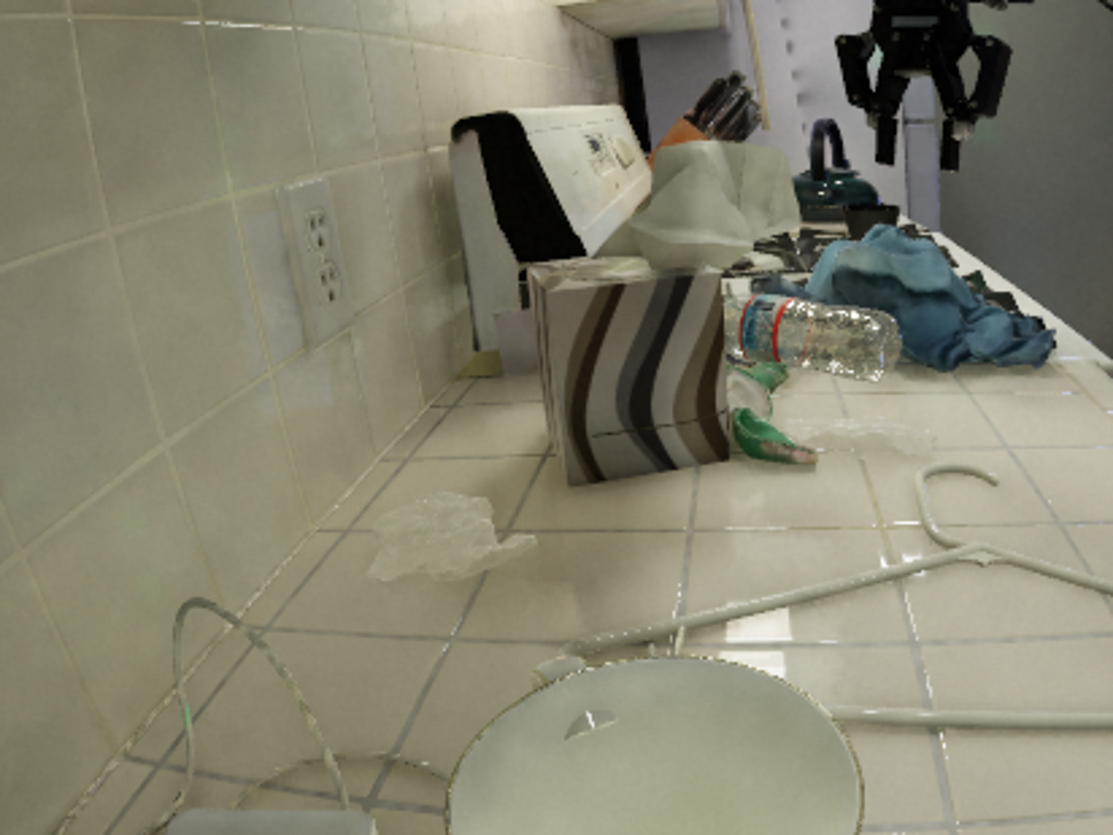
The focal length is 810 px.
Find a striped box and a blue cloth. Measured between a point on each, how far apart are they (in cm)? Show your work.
Striped box: at (595, 325), depth ≈ 48.8 cm
Blue cloth: at (852, 268), depth ≈ 67.2 cm
Difference across the image ≈ 26.4 cm
Depth difference = 67.2 − 48.8 = 18.4 cm
Straight-line distance = √(difference across the image² + depth difference²) = √(26.4² + 18.4²) = 32.2 cm
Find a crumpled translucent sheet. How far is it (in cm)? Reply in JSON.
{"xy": [444, 544], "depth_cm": 45.3}
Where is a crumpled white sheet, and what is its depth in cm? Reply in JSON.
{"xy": [711, 179], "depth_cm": 51.3}
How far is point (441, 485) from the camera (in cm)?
56.2
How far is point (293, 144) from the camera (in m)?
0.49
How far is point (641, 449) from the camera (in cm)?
52.5
